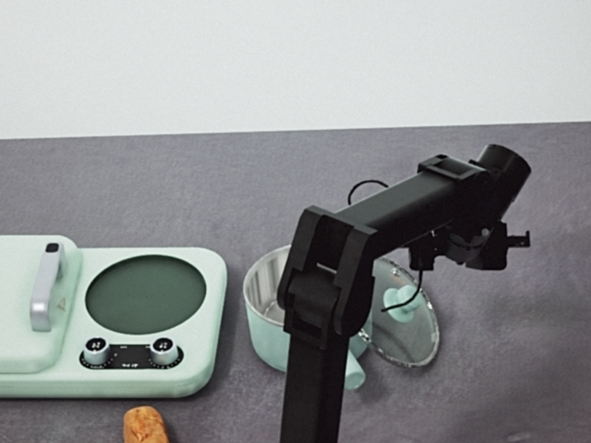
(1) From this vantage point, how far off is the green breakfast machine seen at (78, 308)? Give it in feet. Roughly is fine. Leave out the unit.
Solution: 9
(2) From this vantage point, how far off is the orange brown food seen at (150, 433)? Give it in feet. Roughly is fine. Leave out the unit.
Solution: 9
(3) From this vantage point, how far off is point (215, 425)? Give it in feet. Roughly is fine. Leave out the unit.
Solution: 9
